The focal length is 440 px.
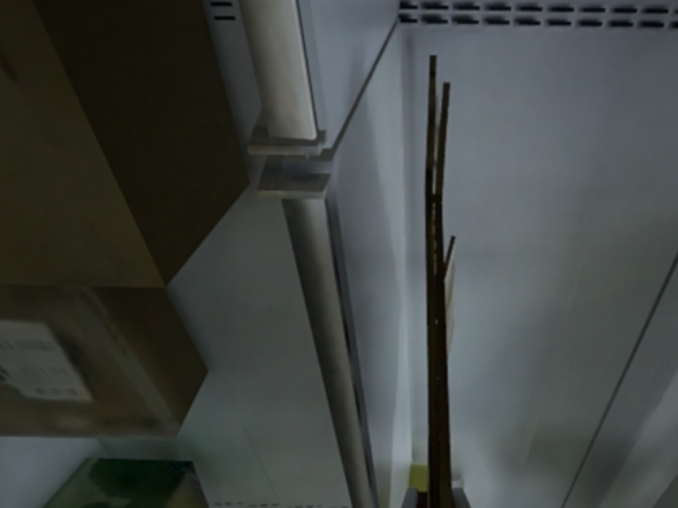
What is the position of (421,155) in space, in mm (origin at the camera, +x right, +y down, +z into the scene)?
(89, -95, 430)

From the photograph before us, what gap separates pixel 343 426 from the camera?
217 millimetres

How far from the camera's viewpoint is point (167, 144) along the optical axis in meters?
0.342

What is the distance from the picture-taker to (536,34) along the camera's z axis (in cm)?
34.9

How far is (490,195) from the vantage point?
436 millimetres

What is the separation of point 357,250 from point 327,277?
0.117ft

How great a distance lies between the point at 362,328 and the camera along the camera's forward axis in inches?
8.21

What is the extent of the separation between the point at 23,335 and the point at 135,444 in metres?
0.455

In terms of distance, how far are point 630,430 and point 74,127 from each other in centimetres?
78.4

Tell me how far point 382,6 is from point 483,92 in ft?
0.521

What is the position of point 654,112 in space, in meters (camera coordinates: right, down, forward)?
(0.290, -0.129, 0.355)

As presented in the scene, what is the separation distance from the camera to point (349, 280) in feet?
0.576

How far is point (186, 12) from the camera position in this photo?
0.368m

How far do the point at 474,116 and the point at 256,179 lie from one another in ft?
0.755

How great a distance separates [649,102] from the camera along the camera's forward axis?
0.352 m

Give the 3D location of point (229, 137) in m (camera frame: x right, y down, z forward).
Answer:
(-0.087, -0.101, 0.432)

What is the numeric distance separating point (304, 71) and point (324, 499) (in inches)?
37.63

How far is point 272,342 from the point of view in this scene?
63.2 centimetres
